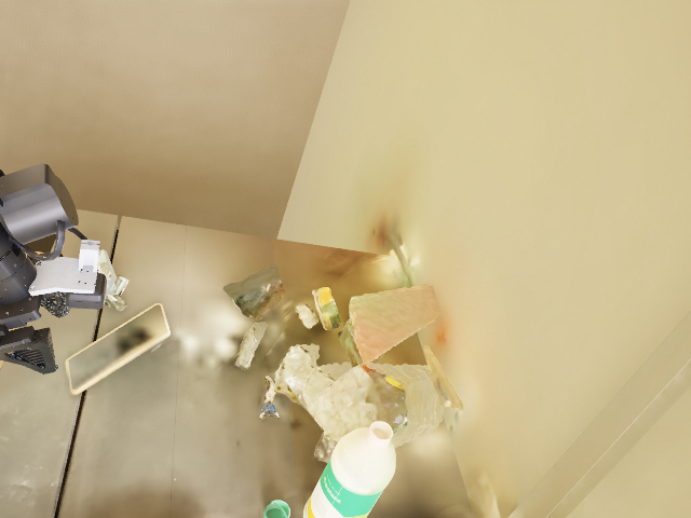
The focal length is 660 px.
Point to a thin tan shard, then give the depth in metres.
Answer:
(449,393), 1.221 metres

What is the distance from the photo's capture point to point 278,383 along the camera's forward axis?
49.40 inches

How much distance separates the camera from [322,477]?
1023 millimetres

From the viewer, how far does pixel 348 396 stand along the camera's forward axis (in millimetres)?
1175

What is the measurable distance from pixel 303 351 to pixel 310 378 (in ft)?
0.20

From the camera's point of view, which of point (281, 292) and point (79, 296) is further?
point (281, 292)

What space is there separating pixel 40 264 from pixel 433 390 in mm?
796

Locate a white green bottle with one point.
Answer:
(357, 474)

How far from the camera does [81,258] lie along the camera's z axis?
754 mm

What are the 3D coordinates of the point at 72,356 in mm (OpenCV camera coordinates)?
(-484, 173, 1177)

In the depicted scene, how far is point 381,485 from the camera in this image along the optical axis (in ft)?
3.16

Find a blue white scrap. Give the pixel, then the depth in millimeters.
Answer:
(269, 386), 1265 millimeters

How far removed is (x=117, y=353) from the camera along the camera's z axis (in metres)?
1.21

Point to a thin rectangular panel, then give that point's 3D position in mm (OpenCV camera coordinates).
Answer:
(83, 367), at (-460, 191, 1166)

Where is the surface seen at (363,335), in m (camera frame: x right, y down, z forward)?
(0.032, 0.136, 1.184)

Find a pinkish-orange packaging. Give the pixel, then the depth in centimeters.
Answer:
(390,310), 129.4 centimeters

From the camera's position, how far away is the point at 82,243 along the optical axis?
0.76 meters

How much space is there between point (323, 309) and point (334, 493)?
18.80 inches

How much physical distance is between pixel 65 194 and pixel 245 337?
0.65 m

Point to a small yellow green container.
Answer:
(332, 316)

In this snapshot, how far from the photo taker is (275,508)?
108.0 centimetres

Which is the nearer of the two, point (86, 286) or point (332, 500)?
point (86, 286)

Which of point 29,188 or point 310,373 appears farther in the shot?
point 310,373
